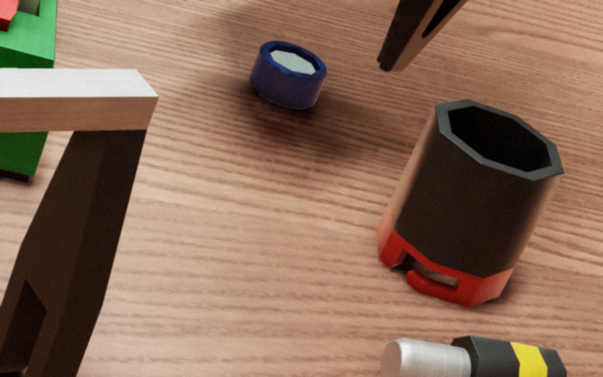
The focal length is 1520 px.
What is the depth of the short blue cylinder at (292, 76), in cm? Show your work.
True span ≈ 2.4 cm
Opposite edges: (254, 61), (321, 88)
Apparent span = √((321 - 254)² + (88 - 61)²) = 72 px
Distance = focal length × true span / apparent span = 1520 × 2.4 / 72 = 50.7 cm
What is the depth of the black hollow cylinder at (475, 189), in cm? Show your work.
True span ≈ 5.9 cm
Opposite edges: (426, 295), (511, 114)
Apparent span = √((511 - 426)² + (295 - 114)²) = 200 px
Distance = focal length × true span / apparent span = 1520 × 5.9 / 200 = 44.8 cm
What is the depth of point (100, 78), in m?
0.294
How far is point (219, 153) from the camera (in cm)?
45.9
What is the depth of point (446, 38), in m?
0.600
